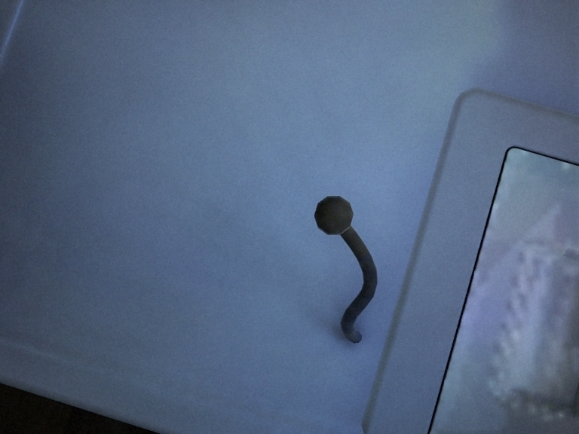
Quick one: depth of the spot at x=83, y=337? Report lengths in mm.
739 millimetres

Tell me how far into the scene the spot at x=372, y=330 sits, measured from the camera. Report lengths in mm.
735 millimetres

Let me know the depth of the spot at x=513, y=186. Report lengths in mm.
750 millimetres

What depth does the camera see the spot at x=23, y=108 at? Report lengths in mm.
773 millimetres

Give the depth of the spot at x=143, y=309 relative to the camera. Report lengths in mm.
742 millimetres

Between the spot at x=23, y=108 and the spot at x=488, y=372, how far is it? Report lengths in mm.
367 millimetres

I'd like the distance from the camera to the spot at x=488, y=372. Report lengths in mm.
724 millimetres

